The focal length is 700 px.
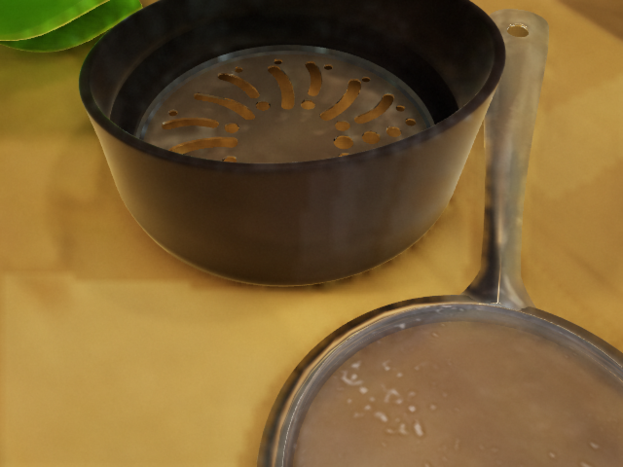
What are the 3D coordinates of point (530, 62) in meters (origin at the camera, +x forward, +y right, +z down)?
(0.187, 0.058, -0.045)

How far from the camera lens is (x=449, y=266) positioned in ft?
0.486

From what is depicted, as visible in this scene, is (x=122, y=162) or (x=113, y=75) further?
(x=113, y=75)

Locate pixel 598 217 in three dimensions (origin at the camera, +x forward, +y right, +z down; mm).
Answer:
(157, 64, -4)

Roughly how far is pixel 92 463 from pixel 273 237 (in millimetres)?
50

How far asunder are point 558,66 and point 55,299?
0.465 feet

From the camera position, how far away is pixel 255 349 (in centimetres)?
13.5

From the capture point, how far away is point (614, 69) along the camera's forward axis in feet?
0.627

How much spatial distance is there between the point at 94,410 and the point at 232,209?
4.4 centimetres

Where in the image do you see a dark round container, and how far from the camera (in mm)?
(128, 81), 167 mm

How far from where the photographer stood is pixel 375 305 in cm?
14.2

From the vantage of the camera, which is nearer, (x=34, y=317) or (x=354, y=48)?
(x=34, y=317)

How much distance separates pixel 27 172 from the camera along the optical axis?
0.541ft

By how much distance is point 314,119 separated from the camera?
0.171m

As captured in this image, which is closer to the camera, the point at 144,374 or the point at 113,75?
the point at 144,374

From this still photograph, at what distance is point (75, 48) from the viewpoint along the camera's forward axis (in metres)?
0.196

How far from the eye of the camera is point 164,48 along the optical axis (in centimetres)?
17.5
